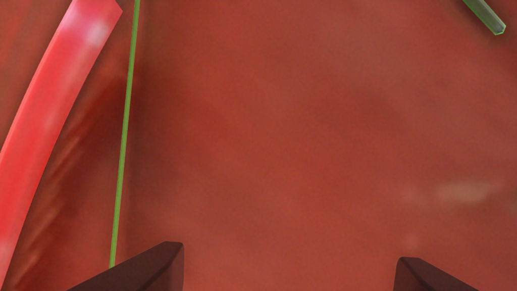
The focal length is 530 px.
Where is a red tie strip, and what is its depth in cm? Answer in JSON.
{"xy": [91, 36], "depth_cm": 12.9}
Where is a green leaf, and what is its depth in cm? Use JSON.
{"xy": [131, 62], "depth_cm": 13.7}
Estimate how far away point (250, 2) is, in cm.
14.3
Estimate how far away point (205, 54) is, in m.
0.143
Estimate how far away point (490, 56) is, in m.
0.143
